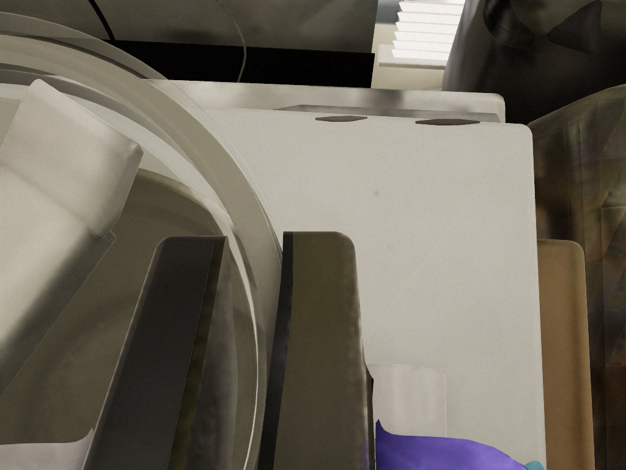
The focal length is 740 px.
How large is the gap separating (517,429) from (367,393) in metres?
0.18

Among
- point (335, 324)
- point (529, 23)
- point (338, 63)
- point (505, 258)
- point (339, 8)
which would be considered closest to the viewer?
point (335, 324)

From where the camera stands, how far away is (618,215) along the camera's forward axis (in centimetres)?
30.0

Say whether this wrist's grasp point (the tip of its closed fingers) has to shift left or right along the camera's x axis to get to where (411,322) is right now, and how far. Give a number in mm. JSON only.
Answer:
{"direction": "right", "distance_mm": 37}

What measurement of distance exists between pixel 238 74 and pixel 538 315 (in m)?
0.81

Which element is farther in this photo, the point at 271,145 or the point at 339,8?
the point at 339,8

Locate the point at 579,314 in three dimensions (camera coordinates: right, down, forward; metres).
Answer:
(0.097, 0.029, 0.267)

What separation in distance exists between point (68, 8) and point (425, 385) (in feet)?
2.80

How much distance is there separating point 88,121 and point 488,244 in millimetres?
178

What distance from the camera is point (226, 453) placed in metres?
0.07

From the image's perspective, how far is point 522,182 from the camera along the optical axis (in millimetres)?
247

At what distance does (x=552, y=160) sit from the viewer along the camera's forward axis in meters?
0.33

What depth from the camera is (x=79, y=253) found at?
86mm

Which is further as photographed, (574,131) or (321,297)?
(574,131)

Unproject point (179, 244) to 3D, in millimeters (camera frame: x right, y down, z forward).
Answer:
(-13, 1, 72)

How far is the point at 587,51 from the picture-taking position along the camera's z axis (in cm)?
51.9

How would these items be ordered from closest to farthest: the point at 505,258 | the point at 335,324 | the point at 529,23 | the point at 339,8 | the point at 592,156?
the point at 335,324 → the point at 505,258 → the point at 592,156 → the point at 529,23 → the point at 339,8

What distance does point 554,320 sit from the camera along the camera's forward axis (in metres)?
0.27

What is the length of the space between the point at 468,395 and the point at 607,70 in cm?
41.4

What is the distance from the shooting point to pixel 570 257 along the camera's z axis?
0.27 metres

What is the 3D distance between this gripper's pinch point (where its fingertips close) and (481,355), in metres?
0.16

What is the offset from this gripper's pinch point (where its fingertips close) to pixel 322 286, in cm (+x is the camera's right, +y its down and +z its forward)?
(0.6, -0.4, -1.6)

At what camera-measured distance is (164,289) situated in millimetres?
66

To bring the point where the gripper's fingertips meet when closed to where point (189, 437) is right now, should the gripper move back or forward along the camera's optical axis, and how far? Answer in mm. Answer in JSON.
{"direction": "back", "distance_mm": 31}

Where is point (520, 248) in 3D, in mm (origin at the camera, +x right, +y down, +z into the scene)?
(68, 4, 240)

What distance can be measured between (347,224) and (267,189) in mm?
30

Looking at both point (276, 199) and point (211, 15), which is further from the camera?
point (211, 15)
